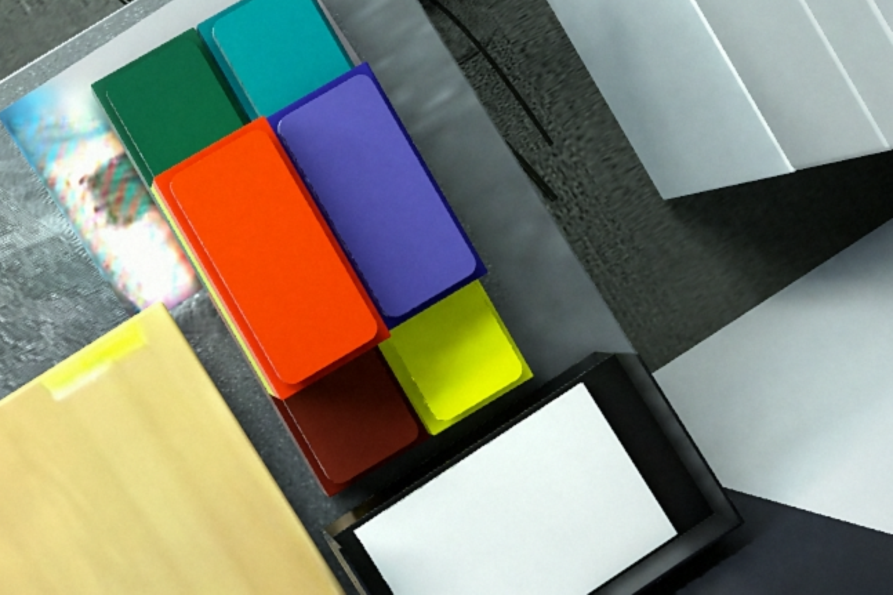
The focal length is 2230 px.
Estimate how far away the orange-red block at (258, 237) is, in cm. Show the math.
Actual size ≈ 18.9 cm
Edge pixels: (207, 147), (335, 369)
Apparent size = sqrt((335 - 207)^2 + (369 - 147)^2) = 256 px
Depth = focal length * actual size / apparent size = 2230 * 18.9 / 256 = 164.6 cm
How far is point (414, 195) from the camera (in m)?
1.704
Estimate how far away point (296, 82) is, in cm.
176.5
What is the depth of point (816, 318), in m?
2.458
